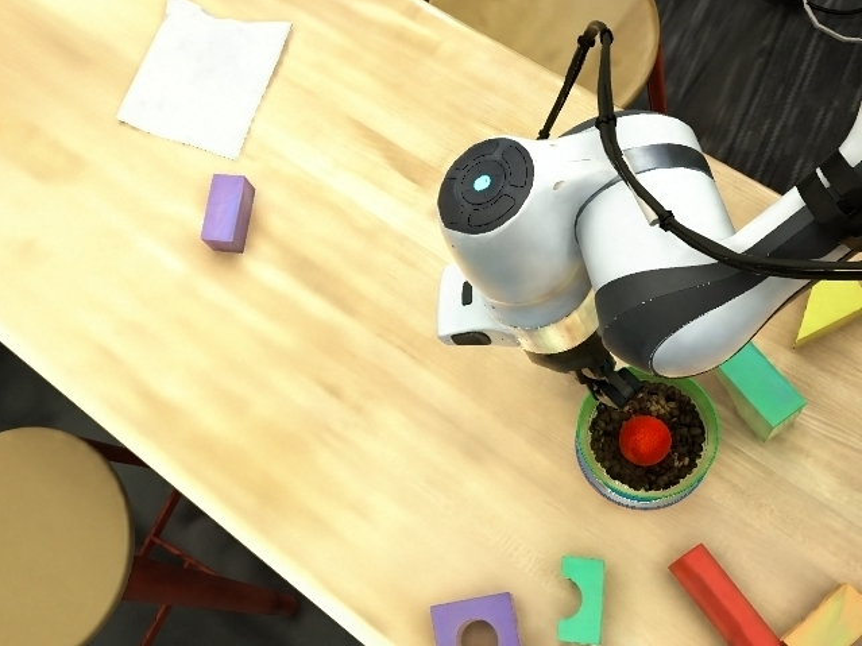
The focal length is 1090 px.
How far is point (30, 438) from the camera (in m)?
1.560
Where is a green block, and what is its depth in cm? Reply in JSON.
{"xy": [753, 386], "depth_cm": 96.0}
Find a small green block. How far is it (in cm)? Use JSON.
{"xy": [591, 633], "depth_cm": 97.2}
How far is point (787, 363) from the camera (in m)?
1.032
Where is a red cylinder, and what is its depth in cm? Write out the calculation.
Location: (745, 623)
Endpoints: (708, 619), (741, 593)
Size in pixels = √((741 − 708)² + (619 − 593)²) = 42 px
Actual size ≈ 3.7 cm
Distance = focal length × actual size ÷ size in pixels = 1090 × 3.7 ÷ 42 = 96.0 cm
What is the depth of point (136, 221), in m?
1.248
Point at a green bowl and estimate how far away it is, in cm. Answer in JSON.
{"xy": [702, 407], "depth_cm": 96.7}
